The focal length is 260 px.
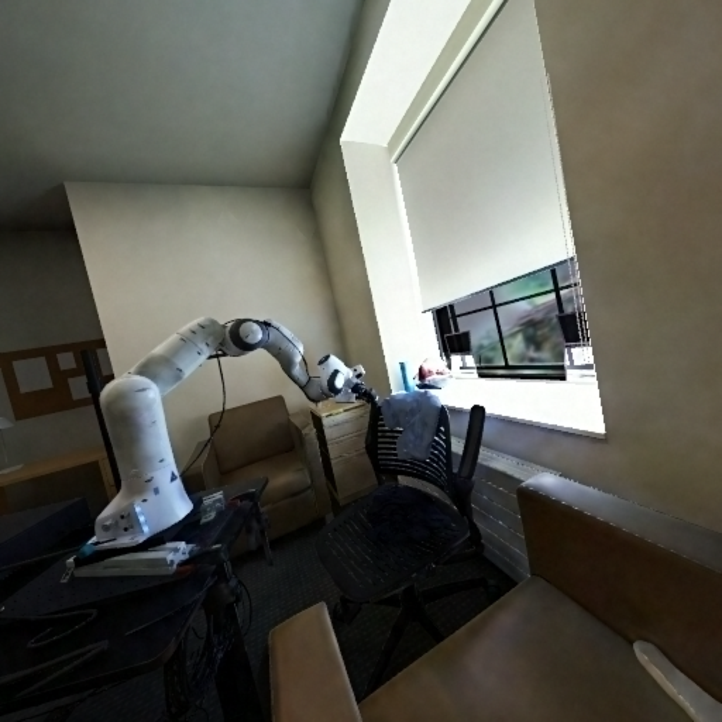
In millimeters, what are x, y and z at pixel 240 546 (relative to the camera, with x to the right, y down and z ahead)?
(-708, 1089, 1542)

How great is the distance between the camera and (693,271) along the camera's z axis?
0.539 meters

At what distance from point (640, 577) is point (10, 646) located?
3.919 ft

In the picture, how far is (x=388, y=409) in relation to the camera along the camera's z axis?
1.170 meters

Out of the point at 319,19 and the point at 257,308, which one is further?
the point at 257,308

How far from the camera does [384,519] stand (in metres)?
1.013

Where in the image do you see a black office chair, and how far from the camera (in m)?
(456, 478), 0.831 m

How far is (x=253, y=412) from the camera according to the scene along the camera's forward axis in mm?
2123

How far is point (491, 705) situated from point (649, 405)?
72.0cm

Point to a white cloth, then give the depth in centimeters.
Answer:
(697, 705), 41.6 centimeters

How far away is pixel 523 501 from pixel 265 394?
2.122 metres

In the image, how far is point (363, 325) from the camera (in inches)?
83.07

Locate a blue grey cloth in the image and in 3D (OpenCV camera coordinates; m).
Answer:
(420, 404), at (0.228, 0.163, 0.996)

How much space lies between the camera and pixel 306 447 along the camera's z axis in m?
1.716

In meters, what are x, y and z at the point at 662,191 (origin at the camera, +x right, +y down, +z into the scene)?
(0.635, -0.358, 0.554)

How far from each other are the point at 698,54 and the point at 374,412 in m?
1.230

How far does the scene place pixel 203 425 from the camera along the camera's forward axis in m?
2.197

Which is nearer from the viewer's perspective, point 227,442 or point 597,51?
point 597,51

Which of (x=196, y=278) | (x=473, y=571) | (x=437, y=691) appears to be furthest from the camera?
(x=196, y=278)

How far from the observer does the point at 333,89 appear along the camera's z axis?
1.668m
